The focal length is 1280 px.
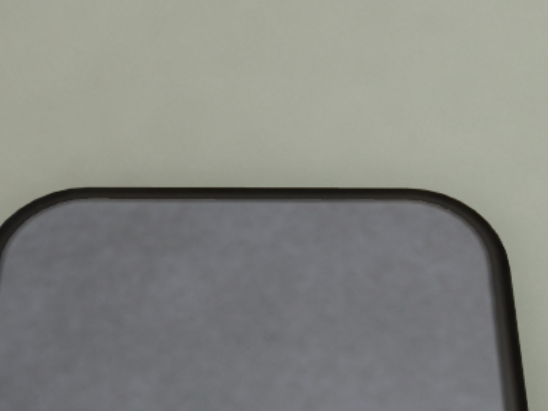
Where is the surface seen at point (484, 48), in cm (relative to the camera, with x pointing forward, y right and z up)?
(14.9, 2.5, 1.9)

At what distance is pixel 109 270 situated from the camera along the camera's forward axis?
9.6cm

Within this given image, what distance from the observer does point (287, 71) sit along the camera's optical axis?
0.147 metres

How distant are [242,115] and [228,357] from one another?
0.056 meters

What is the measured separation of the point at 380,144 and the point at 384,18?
19 mm

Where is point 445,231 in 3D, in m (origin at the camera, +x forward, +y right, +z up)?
(0.098, 0.013, -0.002)

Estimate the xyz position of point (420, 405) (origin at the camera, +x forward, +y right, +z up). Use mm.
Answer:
(89, 10, -14)

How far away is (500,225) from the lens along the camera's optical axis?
0.441 ft

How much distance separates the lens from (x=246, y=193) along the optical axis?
10.0cm

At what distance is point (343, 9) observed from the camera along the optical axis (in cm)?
15.3

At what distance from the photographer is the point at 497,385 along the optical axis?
0.090m

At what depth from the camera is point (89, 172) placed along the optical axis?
0.139m

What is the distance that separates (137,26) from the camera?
0.151m

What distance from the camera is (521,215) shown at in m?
0.135
